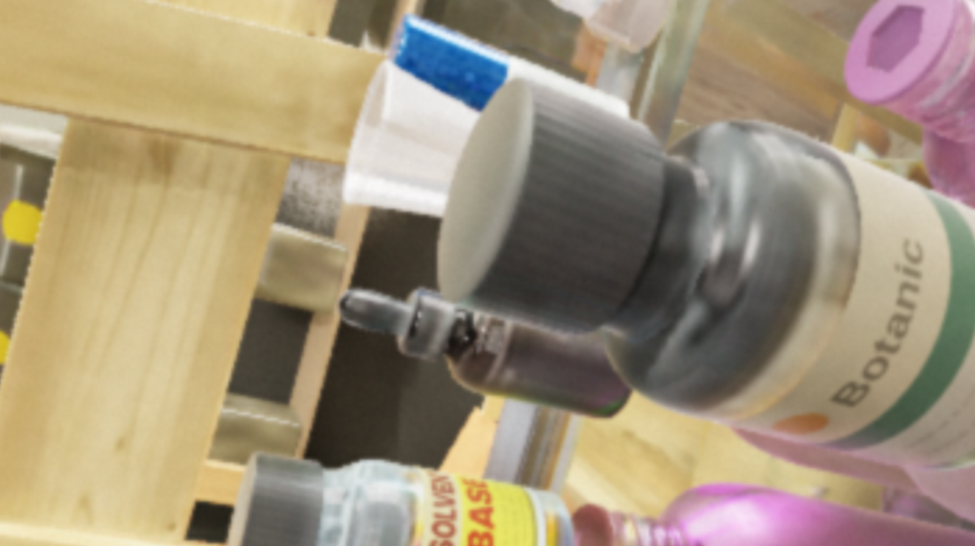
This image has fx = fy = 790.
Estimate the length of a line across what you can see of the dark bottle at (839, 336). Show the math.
Real size ≈ 4.7 cm
Edges: (803, 442), (896, 175)
Size in pixels = √((896 - 803)² + (442 - 175)²) = 283 px
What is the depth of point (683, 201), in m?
0.12
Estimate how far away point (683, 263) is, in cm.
11.9
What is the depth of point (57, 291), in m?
0.38
